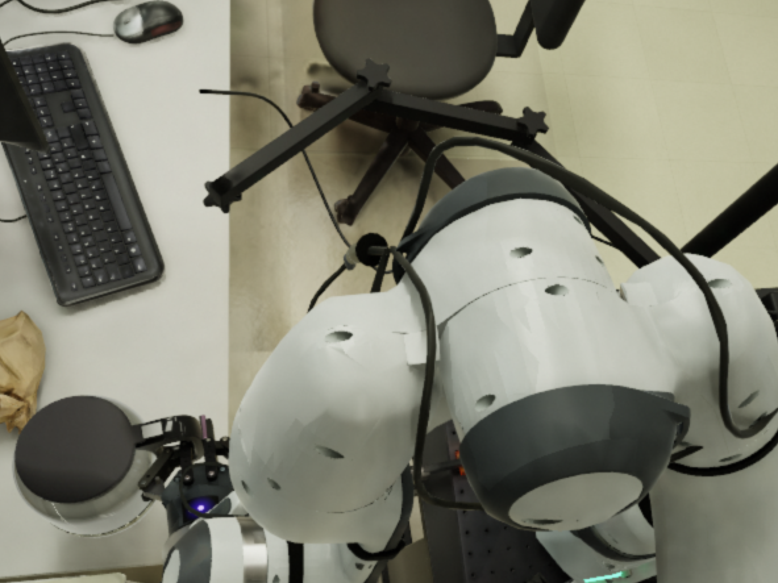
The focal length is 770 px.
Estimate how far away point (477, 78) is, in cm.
177.6
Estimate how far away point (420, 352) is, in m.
0.415
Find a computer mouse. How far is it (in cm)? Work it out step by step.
Position in the image: (162, 12)
Endpoints: (114, 32), (180, 10)
Size in pixels = sqrt((180 - 114)^2 + (32 - 10)^2) = 70 px
True size: about 11.6 cm
Distance from the camera = focal length * true size / size in pixels = 770 * 11.6 / 70 = 127.6 cm
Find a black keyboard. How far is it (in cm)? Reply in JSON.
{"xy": [92, 242], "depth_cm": 116.9}
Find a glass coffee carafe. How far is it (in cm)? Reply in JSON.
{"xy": [71, 436], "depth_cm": 82.5}
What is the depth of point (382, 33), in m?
1.733
